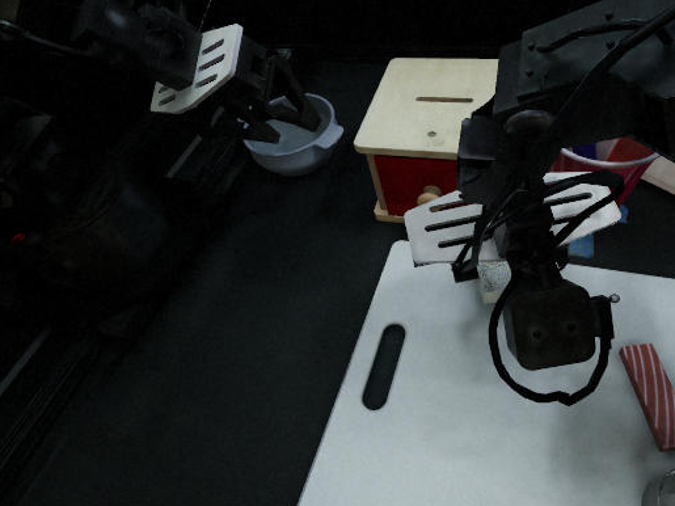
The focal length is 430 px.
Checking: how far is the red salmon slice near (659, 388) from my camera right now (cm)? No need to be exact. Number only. 29
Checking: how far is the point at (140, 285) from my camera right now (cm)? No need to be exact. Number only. 47
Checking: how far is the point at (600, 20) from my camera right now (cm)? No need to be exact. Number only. 16
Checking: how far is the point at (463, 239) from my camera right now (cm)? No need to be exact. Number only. 30
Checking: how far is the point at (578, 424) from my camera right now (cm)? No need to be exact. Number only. 31
